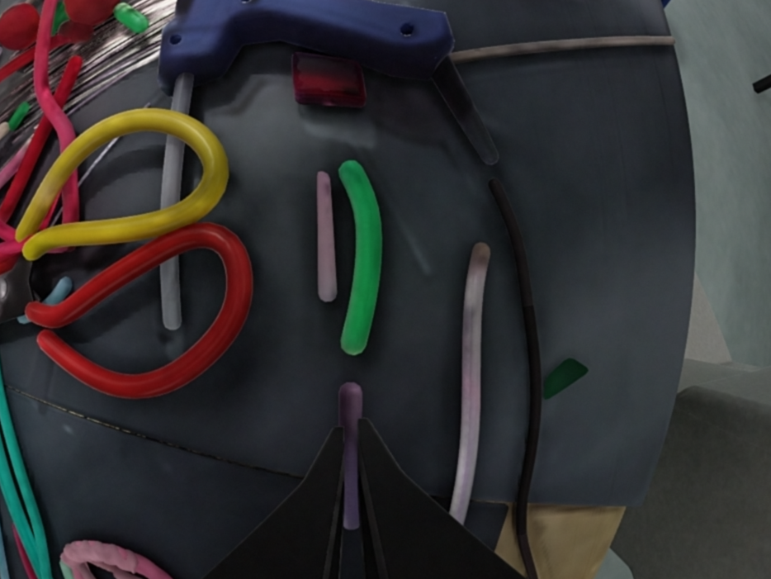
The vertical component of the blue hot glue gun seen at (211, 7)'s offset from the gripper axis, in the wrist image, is 5.4 inches up.
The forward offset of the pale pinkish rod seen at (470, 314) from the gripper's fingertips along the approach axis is 1.3 inches.
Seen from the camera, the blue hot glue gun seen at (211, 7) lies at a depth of 4.4 inches.
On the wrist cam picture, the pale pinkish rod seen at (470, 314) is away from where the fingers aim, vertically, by 1.0 inches up.
